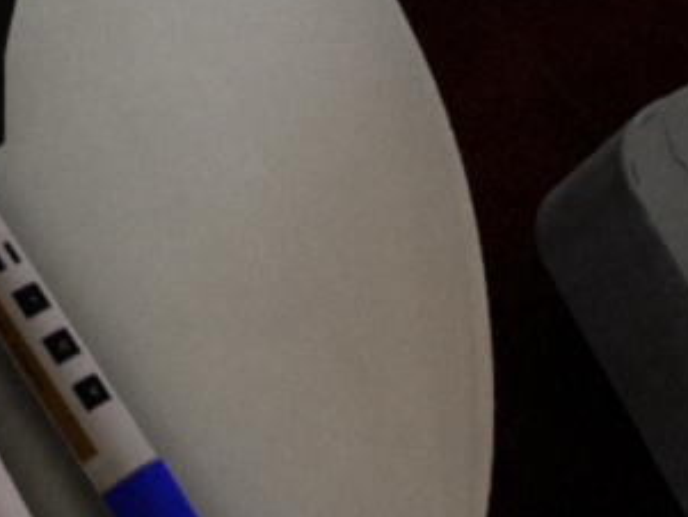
From this vantage point, how far off is the point at (x=51, y=325)?
=> Around 0.436 metres.
So which is further, the point at (x=465, y=133) or the point at (x=74, y=390)?
=> The point at (x=465, y=133).
What's the range from the camera to the point at (x=590, y=458)?
=> Around 1.407 metres.
How far away from the viewer does the point at (x=629, y=513) sit?
=> Around 1.402 metres.
Tell me the distance between the point at (x=629, y=513) and the point at (x=467, y=225).
=> Around 0.960 metres.
The point at (x=467, y=225): more than 0.2 metres from the lens or not? Yes or no?
=> Yes.
